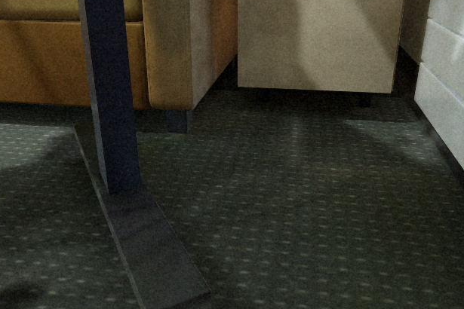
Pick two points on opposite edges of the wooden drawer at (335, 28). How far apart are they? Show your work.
True span ≈ 38.1 cm
Endpoints: (237, 28), (399, 29)
Apparent span = √((399 - 237)² + (29 - 28)²) = 162 px
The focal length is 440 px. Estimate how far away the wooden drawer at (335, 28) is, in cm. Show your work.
Distance from the camera = focal length × true span / apparent span = 440 × 38.1 / 162 = 103.5 cm
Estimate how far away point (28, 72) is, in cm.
104.6
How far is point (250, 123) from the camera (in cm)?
112.3
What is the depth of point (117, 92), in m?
0.610
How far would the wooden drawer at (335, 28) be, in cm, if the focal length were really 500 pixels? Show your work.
Distance from the camera = focal length × true span / apparent span = 500 × 38.1 / 162 = 117.6 cm
